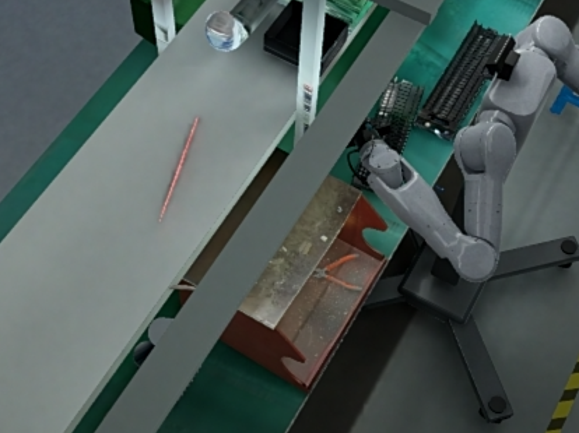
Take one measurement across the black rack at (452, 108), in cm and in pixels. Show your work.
Real span ≈ 12.6 cm
Edges: (445, 68), (479, 88)
Span in pixels = √((479 - 445)² + (88 - 68)²) = 39 px
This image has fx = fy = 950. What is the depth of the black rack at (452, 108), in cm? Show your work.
Depth = focal length · real span / span in pixels = 950 · 12.6 / 39 = 306.9 cm
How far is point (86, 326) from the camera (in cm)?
215.5
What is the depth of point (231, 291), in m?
1.680
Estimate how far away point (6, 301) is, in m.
2.193
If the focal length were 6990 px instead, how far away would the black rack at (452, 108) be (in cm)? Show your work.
Depth = focal length · real span / span in pixels = 6990 · 12.6 / 39 = 2258.3 cm
